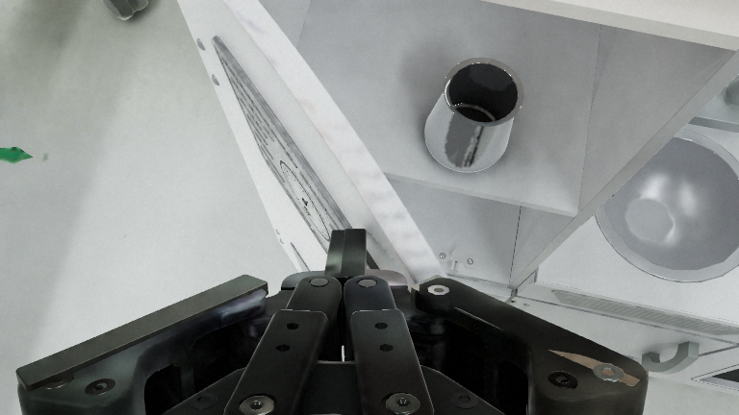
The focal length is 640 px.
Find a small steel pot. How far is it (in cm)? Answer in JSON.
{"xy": [462, 110], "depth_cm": 49.8}
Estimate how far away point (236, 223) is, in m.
1.118
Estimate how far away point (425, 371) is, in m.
0.134
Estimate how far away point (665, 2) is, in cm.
26.9
